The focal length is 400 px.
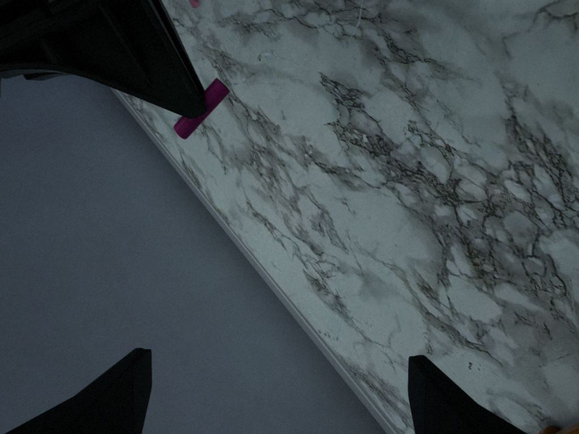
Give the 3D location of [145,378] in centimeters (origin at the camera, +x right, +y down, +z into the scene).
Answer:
(-3.9, 4.4, 10.9)

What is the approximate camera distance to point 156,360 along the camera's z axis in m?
0.529

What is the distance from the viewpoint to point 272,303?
2.133 ft

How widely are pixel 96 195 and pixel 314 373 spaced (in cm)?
45.1

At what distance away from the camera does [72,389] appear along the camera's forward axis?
0.474 metres

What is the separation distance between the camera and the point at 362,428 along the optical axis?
564 mm

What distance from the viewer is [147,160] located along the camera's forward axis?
0.764m

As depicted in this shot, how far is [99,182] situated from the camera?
69.0cm

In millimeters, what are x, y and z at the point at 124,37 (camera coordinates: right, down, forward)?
(-95, -104, 233)

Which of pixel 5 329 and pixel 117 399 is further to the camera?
pixel 5 329

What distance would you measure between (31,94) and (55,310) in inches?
18.64

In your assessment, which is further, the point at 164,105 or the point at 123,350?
the point at 123,350

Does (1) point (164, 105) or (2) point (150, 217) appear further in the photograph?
(2) point (150, 217)

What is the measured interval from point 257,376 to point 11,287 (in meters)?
0.346

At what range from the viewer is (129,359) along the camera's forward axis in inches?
4.14

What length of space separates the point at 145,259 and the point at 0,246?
7.46 inches

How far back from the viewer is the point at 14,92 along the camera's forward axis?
761 mm
